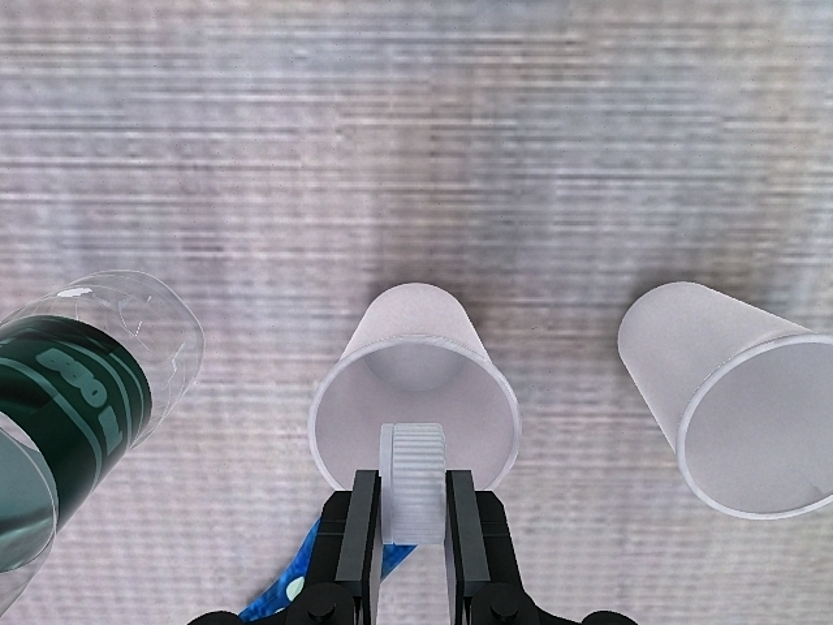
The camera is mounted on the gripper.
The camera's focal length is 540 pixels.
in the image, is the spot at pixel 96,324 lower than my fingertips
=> no
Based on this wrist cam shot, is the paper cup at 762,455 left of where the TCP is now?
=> no
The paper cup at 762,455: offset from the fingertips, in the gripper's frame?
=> 131 mm right / 26 mm down / 63 mm forward
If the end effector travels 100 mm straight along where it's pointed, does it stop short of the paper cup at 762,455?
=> no
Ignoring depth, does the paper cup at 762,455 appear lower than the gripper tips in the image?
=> no
